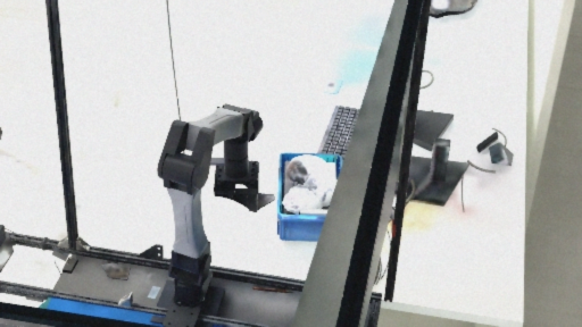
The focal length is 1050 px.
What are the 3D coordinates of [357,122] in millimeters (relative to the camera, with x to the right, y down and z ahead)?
(78, -49, 1233)

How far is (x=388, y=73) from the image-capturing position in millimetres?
1566

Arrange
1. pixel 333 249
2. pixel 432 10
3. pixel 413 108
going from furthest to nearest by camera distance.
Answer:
1. pixel 432 10
2. pixel 413 108
3. pixel 333 249

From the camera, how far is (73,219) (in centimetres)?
246.5

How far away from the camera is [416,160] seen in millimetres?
2924

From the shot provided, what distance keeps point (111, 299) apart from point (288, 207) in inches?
19.42

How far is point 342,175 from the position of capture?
3.824 ft

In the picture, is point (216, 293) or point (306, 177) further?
point (306, 177)

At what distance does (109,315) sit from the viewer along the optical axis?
2.358 metres

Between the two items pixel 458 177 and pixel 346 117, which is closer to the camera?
pixel 458 177

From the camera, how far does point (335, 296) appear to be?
1.313m

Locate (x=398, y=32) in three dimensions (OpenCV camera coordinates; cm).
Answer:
(16.8, -20.5, 163.6)

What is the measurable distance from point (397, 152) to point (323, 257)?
103.3 centimetres

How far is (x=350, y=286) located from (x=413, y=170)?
194.1cm

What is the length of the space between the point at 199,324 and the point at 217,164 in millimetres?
373

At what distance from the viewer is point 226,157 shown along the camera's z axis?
94.91 inches

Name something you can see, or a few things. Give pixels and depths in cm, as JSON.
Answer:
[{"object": "plate", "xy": [118, 269], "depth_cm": 249.4}]

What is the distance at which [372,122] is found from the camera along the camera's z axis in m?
1.429
